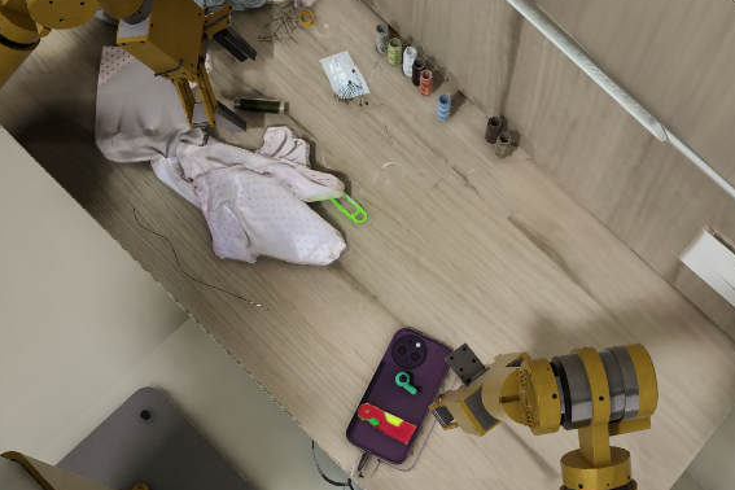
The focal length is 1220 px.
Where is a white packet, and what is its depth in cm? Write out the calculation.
Position in the image: (337, 78)
Edges: (334, 54), (354, 97)
Apparent size = √((354 − 334)² + (97 − 54)²) = 47 px
Physical size ≈ 6.3 cm
Depth = focal length × physical size / apparent size = 1220 × 6.3 / 47 = 163.5 cm
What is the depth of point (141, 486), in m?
2.09
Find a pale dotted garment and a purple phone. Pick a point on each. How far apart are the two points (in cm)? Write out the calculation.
Pale dotted garment: at (267, 178), depth ≈ 146.9 cm
Purple phone: at (412, 351), depth ≈ 145.6 cm
Offset across the image ≈ 27.1 cm
Depth offset = 146.9 − 145.6 = 1.3 cm
Distance = √(offset across the image² + depth offset²) = √(27.1² + 1.3²) = 27.1 cm
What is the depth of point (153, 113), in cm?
150.1
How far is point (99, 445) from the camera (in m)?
2.12
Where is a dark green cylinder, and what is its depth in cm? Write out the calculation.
Position in the image: (261, 106)
Edges: (234, 103), (285, 107)
Apparent size = √((285 − 234)² + (107 − 103)²) = 51 px
Physical size ≈ 6.3 cm
Depth = focal length × physical size / apparent size = 1220 × 6.3 / 51 = 150.7 cm
